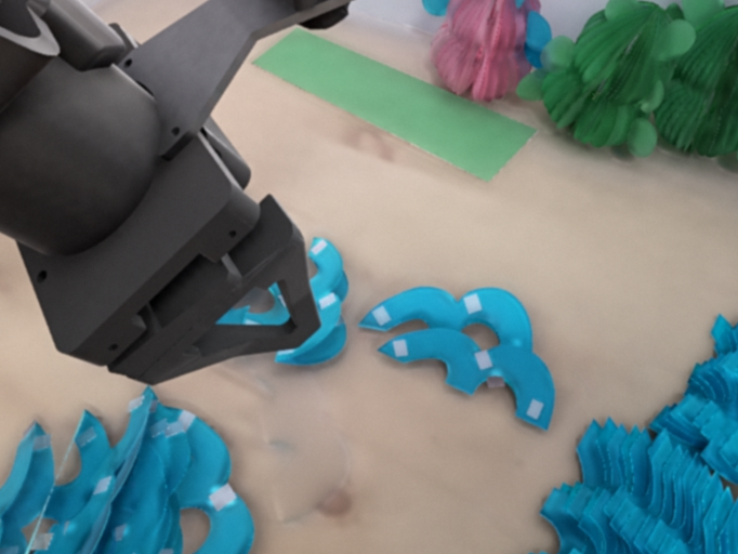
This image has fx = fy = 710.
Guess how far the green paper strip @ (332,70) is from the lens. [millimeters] 556 mm
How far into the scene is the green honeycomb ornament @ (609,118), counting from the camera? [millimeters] 478 mm
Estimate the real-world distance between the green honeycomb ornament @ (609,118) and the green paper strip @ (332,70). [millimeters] 212 mm
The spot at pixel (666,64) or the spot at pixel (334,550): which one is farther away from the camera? The spot at pixel (666,64)
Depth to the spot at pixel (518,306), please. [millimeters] 390 mm
